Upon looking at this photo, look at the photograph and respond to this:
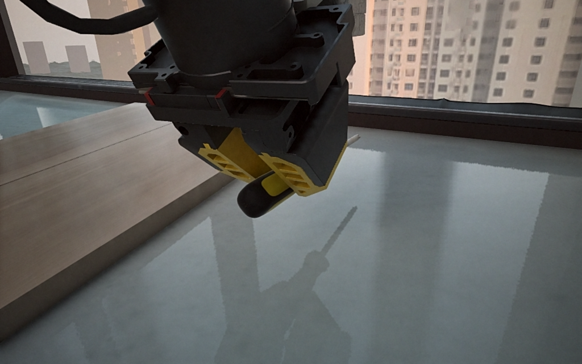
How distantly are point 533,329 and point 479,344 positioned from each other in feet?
0.098

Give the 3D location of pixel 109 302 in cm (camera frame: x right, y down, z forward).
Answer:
(-9.8, 6.5, 19.4)

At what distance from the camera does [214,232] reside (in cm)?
25.7

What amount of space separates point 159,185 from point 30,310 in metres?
0.133

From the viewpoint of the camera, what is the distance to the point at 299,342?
0.543 feet

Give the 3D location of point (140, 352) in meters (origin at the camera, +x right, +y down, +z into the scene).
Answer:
(-0.069, 0.077, 0.163)

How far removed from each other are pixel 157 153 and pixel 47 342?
230 millimetres

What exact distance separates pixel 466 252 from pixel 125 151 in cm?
33.6

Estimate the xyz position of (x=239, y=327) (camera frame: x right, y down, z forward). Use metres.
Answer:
(-0.025, 0.071, 0.175)

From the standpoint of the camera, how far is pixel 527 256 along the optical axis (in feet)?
0.720

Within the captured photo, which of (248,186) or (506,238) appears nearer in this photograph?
(248,186)

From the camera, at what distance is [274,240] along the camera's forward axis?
245 millimetres

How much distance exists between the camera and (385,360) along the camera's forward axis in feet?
0.510

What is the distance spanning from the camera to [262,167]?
0.707 feet

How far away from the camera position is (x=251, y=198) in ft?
0.608

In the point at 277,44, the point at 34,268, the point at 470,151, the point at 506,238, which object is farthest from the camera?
the point at 470,151

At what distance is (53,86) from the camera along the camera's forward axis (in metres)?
0.833

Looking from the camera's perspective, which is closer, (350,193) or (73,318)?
(73,318)

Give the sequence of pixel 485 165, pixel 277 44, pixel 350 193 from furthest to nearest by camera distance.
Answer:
pixel 485 165, pixel 350 193, pixel 277 44

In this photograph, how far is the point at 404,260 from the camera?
0.720 feet

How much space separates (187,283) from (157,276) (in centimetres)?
2.1

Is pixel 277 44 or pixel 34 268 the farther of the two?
pixel 34 268

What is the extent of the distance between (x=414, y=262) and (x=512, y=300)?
0.171ft
